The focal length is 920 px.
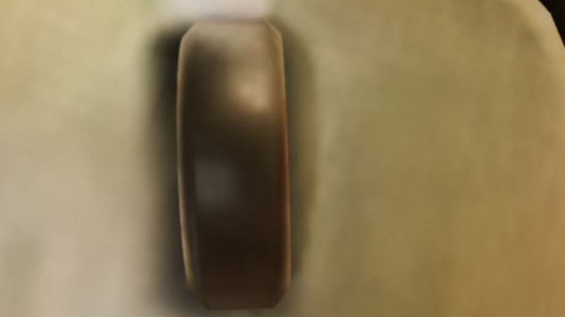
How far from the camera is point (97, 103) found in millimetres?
64

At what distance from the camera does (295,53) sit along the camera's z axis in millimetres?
65

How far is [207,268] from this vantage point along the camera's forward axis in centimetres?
5.8

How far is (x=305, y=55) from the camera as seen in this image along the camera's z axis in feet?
0.215

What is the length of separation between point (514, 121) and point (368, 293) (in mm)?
17

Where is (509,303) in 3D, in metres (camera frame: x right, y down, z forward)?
(0.016, 0.010, 0.066)

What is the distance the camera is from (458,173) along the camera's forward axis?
65 mm

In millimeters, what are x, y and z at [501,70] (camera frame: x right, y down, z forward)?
(16, -6, 68)

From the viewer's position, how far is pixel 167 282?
62mm

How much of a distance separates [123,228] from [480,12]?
0.031 meters

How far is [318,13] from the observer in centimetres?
6.6

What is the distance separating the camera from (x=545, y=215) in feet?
0.222

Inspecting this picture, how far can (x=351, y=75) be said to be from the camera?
66mm

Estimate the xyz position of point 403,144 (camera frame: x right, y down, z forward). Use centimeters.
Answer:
(0.8, -0.1, 6.5)

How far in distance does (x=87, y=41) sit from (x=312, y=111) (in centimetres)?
1.7

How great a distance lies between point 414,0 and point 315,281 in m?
0.022
